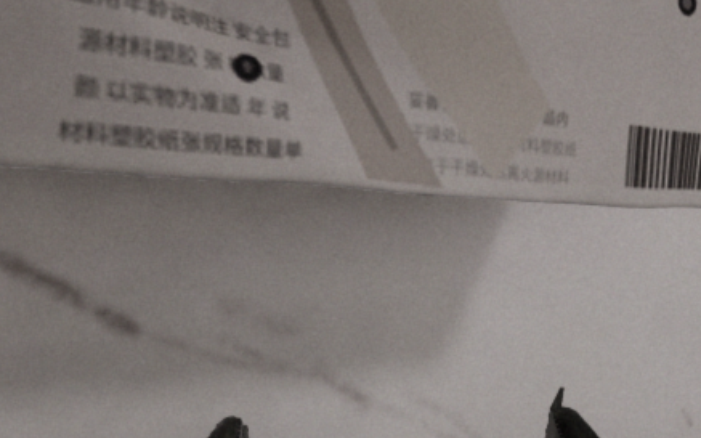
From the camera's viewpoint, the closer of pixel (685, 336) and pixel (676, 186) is pixel (676, 186).
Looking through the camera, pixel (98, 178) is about 5.5 in away.
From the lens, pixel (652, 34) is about 4.0 in away.
